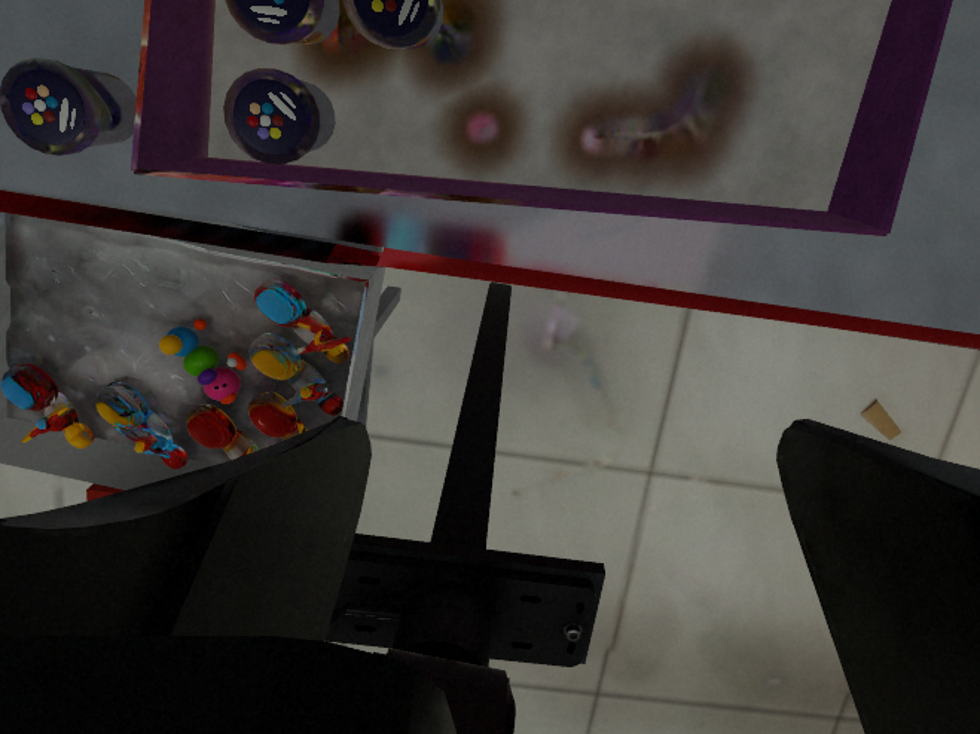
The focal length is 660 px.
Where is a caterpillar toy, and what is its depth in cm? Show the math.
Position in the image: (201, 361)
Edges: (175, 327), (238, 390)
Size in the image = √((238 - 175)² + (390 - 327)²) = 89 px
Physical size ≈ 8.1 cm
Distance = focal length · physical size / size in the image = 660 · 8.1 / 89 = 60.1 cm
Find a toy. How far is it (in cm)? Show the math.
Position in the image: (280, 297)
Edges: (258, 286), (340, 362)
Size in the image = √((340 - 258)² + (362 - 286)²) = 112 px
Physical size ≈ 10.1 cm
Distance = focal length · physical size / size in the image = 660 · 10.1 / 112 = 59.5 cm
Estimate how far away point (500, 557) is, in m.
0.46
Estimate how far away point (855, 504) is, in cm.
10.5
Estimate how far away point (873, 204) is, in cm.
36.5
